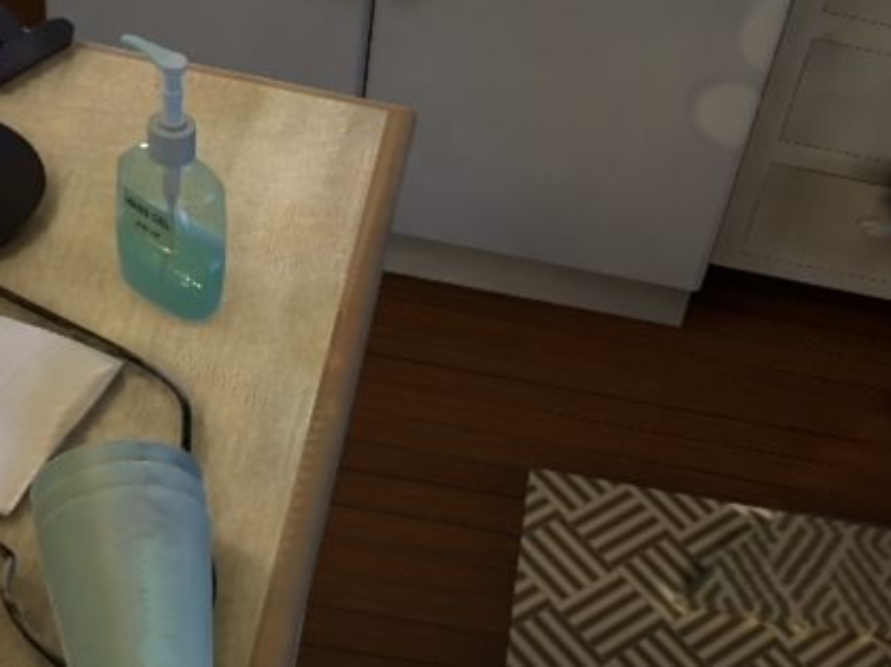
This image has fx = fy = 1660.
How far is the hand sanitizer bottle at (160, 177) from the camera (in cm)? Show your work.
Real size ≈ 6.0 cm
Edges: (117, 177), (219, 177)
Size in pixels = 219 − 117 = 102 px
Depth = focal length × real size ÷ size in pixels = 1660 × 6.0 ÷ 102 = 97.6 cm
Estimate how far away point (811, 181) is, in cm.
239.6
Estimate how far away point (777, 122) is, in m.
2.324
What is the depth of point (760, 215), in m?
2.446
